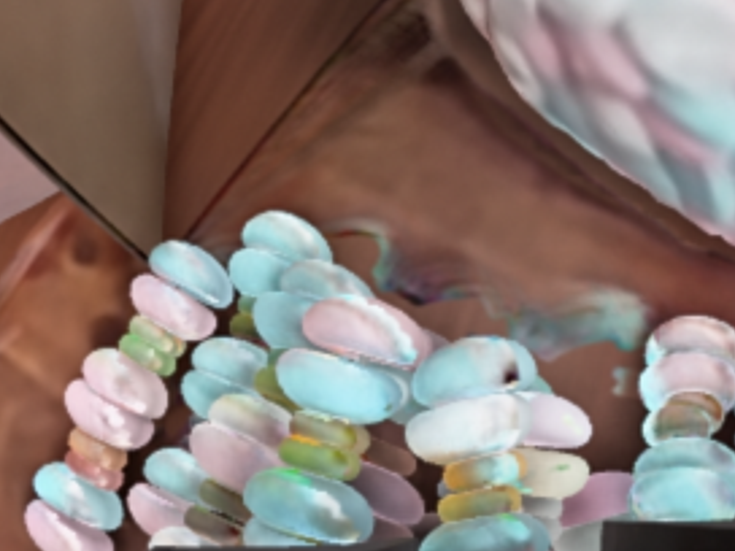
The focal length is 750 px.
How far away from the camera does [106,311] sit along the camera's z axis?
0.751 ft

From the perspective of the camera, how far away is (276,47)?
0.25 meters

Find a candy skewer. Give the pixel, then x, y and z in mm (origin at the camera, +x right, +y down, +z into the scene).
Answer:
(466, 374), at (19, 19, 144)

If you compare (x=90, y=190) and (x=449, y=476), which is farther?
(x=90, y=190)

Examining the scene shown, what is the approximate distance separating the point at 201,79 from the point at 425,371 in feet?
0.50

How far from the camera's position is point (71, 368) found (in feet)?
0.74

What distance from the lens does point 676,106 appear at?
152mm

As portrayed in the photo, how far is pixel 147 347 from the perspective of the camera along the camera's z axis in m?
0.20

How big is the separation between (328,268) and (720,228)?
10.1 centimetres

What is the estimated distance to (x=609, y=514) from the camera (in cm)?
16.5

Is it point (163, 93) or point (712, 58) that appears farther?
point (163, 93)

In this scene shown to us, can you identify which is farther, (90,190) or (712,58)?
(90,190)

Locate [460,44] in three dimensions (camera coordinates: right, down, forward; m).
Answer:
(0.030, -0.077, 0.242)

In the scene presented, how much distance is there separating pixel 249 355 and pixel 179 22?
13.8cm

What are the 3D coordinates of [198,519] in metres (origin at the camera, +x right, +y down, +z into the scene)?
(-0.039, 0.055, 0.163)

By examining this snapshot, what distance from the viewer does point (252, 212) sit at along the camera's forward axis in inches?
9.16

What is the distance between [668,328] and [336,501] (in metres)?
0.10

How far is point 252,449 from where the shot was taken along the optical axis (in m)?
0.16
